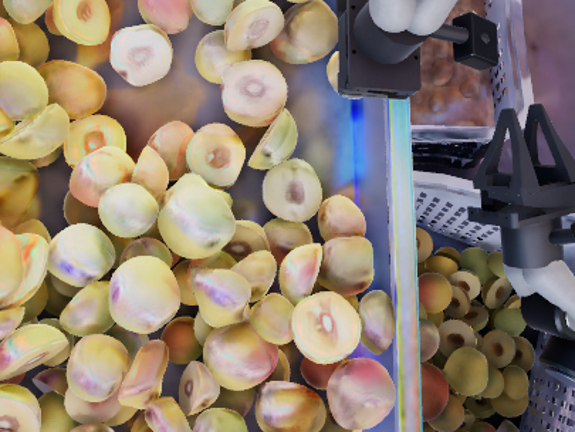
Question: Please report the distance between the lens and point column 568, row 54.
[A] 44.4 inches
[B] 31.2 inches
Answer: [A]

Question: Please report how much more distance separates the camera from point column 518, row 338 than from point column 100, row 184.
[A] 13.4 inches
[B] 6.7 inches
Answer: [A]

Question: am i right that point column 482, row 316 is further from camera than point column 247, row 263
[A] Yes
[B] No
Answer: [A]

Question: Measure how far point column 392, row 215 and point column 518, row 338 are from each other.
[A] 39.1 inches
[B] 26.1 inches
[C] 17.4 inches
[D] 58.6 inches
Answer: [C]

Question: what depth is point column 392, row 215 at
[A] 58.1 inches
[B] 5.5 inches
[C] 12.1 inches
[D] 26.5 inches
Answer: [D]

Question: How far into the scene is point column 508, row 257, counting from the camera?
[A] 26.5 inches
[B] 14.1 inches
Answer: [A]

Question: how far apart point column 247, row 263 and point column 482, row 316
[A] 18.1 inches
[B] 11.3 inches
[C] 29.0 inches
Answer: [A]

